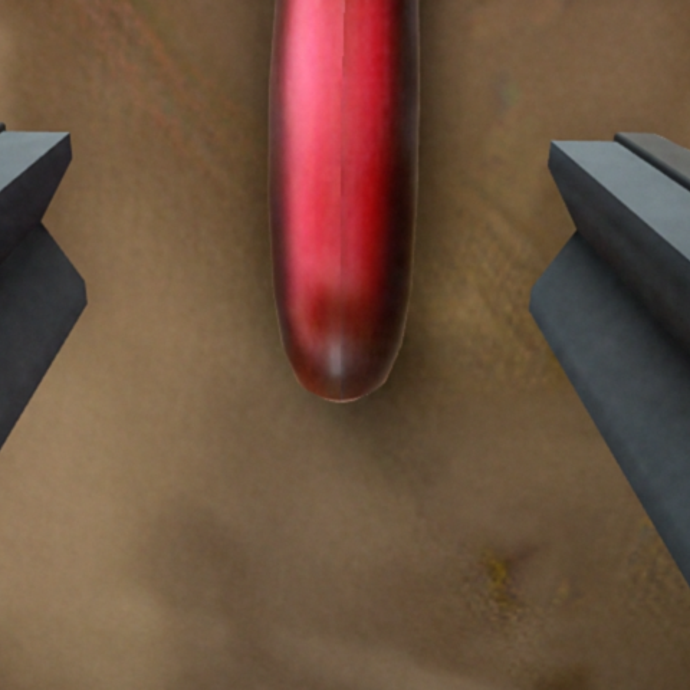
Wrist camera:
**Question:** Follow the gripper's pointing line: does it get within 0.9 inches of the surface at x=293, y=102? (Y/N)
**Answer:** Y.

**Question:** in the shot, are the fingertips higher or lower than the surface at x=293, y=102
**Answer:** Lower.

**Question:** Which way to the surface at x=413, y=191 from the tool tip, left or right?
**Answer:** Right.

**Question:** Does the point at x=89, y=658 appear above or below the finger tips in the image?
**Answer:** Below.

